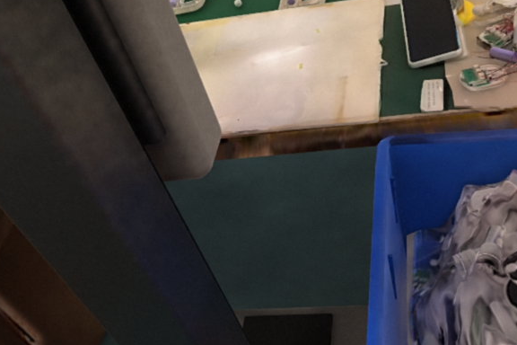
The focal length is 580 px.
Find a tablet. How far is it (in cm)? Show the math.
Pixel: (424, 26)
Edges: (404, 30), (454, 19)
Span in the image = √((454 - 404)² + (30 - 19)²) = 51 px
Real span ≈ 7.6 cm
Depth = focal length · real span / span in the image = 580 · 7.6 / 51 = 86.4 cm
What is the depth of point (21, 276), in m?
1.298
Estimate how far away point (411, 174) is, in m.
0.811
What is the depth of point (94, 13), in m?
0.497
